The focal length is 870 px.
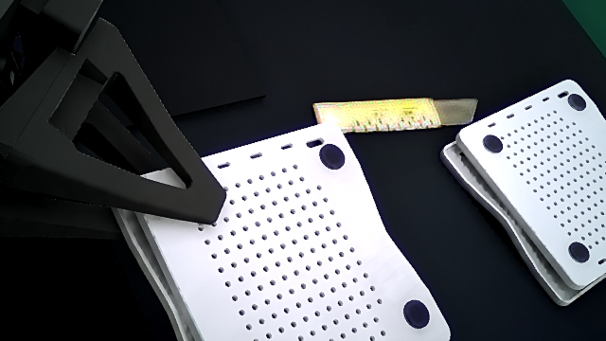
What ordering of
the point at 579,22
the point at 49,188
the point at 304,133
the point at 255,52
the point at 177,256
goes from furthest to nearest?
1. the point at 579,22
2. the point at 255,52
3. the point at 304,133
4. the point at 177,256
5. the point at 49,188

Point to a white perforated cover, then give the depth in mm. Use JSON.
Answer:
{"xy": [584, 144], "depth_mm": 494}

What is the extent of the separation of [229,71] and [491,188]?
152 mm

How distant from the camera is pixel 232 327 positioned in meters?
0.305

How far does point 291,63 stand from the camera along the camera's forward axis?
0.476 m

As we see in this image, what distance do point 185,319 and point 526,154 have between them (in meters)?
0.245

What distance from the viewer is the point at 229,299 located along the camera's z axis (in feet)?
1.016

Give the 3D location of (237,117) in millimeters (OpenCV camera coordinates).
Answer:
(-34, -27, 445)

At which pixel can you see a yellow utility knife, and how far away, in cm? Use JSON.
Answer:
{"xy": [420, 112], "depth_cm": 48.2}

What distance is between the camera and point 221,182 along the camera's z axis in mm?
331

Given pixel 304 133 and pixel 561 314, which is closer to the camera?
pixel 304 133

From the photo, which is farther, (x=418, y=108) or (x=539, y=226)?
(x=418, y=108)

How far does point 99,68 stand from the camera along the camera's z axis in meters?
0.299

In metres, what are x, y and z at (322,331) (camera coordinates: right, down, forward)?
(0.007, 0.060, 0.322)

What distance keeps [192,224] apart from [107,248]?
28.56 inches

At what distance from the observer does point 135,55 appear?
1.447ft

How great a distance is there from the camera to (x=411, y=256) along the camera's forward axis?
43.3 centimetres

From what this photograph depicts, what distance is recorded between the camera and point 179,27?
460 mm

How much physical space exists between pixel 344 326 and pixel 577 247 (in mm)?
177
